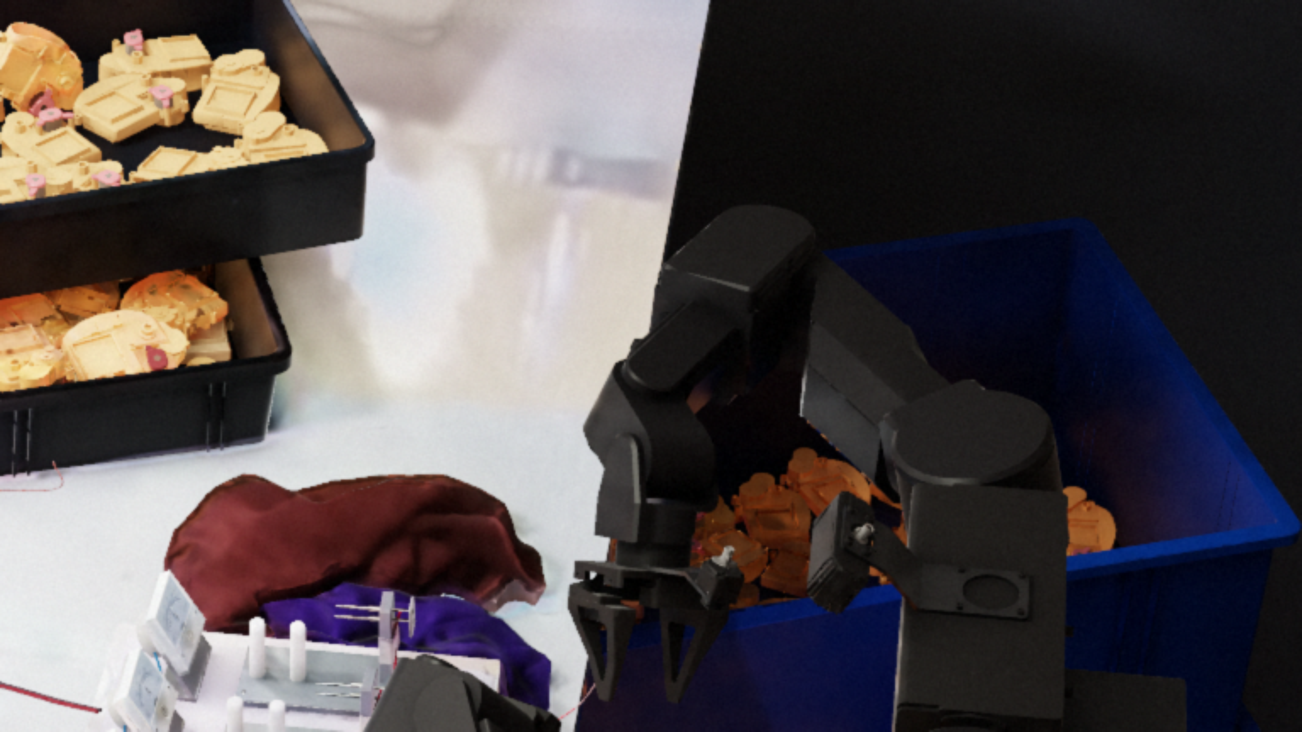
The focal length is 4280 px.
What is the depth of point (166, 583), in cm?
334.3
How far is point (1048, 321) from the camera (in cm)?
475.6
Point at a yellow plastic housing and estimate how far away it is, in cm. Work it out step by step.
Position in the image: (238, 104)
Endpoints: (202, 92), (279, 92)
Size in the image = 279 - 202 = 77 px
Actual size ≈ 7.4 cm
Depth = focal length × actual size / size in the image = 4280 × 7.4 / 77 = 411.3 cm
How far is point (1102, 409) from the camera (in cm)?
468.1
